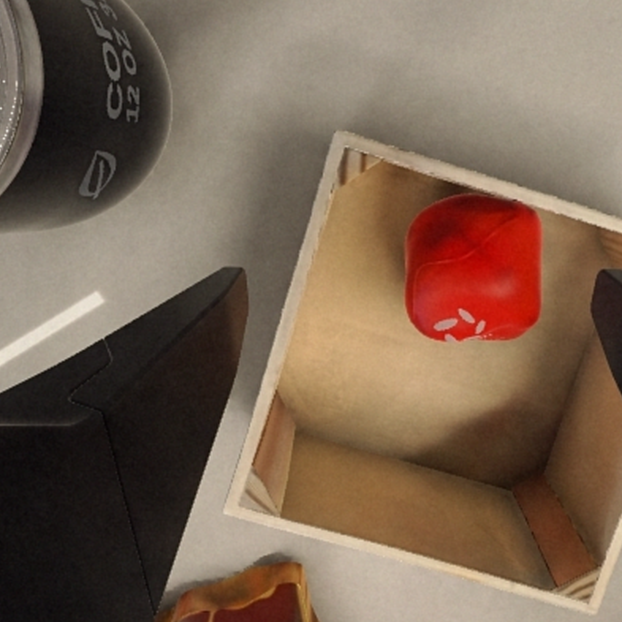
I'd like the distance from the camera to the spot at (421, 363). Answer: Roughly 0.243 metres.
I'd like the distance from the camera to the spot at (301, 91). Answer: Roughly 0.218 metres.
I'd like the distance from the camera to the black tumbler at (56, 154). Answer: Roughly 0.135 metres.
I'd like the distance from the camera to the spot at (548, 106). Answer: Roughly 0.212 metres.
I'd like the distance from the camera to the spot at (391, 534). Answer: Roughly 0.206 metres.
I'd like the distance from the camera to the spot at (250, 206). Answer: Roughly 0.233 metres.
